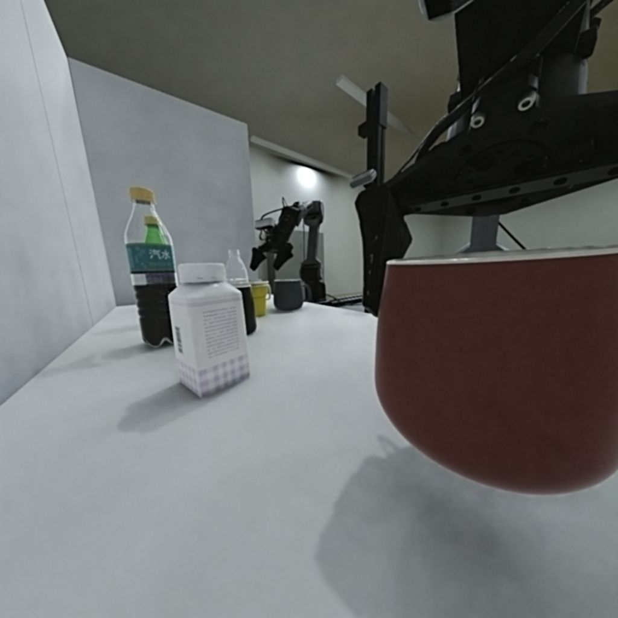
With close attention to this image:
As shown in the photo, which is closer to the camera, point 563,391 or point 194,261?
point 563,391

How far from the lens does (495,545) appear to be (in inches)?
3.50

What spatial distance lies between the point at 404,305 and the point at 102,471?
195 millimetres

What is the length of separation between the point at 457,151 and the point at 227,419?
0.746 feet

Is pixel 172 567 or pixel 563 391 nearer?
pixel 563 391

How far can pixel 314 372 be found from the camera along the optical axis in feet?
0.80

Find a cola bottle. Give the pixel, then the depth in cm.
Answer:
(155, 318), 33.3 cm

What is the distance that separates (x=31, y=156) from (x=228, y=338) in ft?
1.53

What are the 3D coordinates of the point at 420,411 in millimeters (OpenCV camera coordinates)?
(43, 39, 82)

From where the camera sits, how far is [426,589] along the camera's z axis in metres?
0.08

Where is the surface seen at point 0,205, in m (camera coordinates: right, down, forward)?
(-0.355, -0.119, 0.246)

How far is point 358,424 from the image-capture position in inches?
6.30

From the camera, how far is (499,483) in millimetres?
72

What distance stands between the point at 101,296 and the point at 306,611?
839 millimetres

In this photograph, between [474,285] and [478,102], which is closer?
[474,285]

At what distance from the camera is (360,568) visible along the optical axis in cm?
8.3

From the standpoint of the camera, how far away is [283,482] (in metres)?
0.12

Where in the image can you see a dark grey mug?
[294,298]

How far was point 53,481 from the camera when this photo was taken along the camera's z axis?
0.403ft
